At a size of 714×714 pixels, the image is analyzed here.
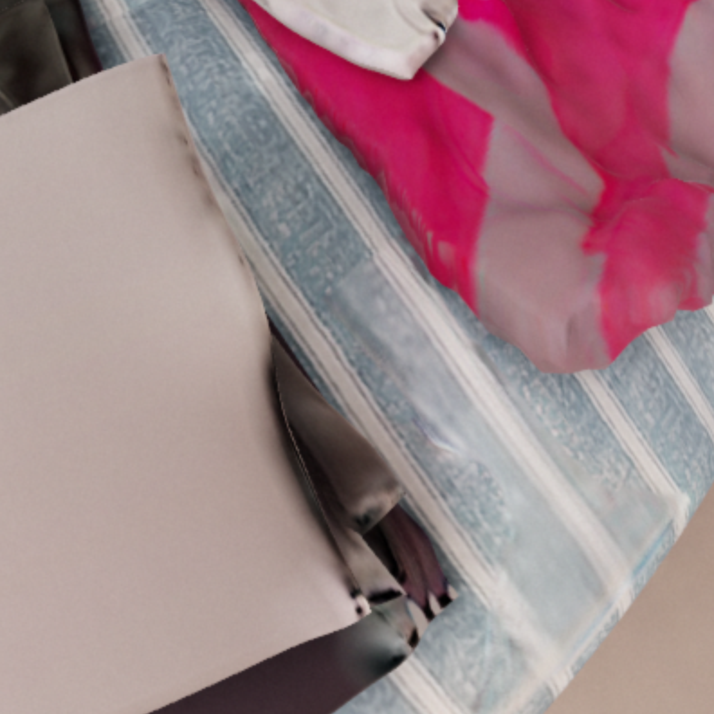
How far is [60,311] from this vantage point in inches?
8.92

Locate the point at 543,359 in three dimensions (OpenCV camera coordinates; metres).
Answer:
(0.113, 0.002, 0.355)

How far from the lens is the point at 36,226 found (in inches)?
9.12

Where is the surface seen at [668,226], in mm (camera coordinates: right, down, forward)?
(207, -87, 359)

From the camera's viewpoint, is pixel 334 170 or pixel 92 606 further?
pixel 334 170

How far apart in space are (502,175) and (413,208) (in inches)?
2.69

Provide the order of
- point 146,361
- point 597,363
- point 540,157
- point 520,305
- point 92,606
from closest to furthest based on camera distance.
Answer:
1. point 92,606
2. point 146,361
3. point 520,305
4. point 597,363
5. point 540,157

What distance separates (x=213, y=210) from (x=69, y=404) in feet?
0.34

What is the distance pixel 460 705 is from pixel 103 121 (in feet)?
1.23

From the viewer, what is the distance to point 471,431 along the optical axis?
0.38 m

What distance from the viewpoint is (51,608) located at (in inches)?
7.78

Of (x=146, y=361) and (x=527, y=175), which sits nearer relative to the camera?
(x=146, y=361)

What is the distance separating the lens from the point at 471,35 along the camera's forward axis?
1.383ft

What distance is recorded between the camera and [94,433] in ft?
0.72

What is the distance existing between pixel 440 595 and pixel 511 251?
211mm

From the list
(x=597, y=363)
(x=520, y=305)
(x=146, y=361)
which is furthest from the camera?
(x=597, y=363)

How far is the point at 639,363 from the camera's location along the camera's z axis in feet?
1.38

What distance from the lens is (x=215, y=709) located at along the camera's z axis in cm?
25.6

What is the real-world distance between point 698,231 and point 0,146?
43.1 centimetres

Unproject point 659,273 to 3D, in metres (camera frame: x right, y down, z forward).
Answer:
(0.184, -0.050, 0.334)

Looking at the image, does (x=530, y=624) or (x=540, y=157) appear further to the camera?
(x=540, y=157)

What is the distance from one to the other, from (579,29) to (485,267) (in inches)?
11.62

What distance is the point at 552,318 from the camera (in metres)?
0.33
